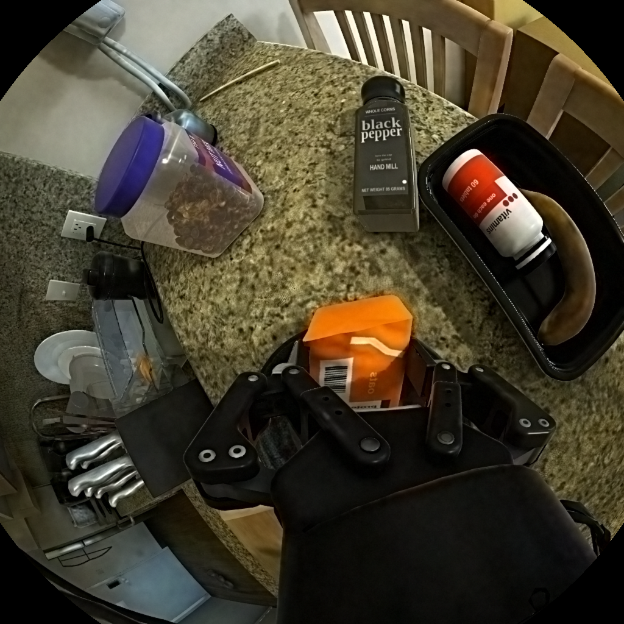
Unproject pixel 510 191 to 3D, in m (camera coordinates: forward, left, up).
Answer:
(0.140, -0.150, 0.091)

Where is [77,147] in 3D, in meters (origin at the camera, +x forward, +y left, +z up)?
(0.305, 0.496, 0.347)

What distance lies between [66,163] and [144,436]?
578 mm

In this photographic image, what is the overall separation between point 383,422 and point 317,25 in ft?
2.35

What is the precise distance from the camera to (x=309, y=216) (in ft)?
0.89

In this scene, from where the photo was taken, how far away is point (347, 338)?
0.15m

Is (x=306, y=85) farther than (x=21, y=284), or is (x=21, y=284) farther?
(x=21, y=284)

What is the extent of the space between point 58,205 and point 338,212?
0.62 m

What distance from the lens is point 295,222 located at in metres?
0.28

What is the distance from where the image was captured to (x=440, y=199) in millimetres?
209

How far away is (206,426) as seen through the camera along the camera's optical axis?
0.08 meters

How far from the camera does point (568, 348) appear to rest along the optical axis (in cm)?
14.5

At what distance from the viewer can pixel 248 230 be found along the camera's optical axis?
12.01 inches

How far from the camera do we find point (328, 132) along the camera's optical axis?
262 millimetres

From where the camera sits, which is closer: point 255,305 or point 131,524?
point 255,305

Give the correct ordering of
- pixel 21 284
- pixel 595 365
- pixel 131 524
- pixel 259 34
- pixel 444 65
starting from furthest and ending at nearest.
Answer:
pixel 131 524
pixel 21 284
pixel 259 34
pixel 444 65
pixel 595 365

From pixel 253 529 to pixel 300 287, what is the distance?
0.51m
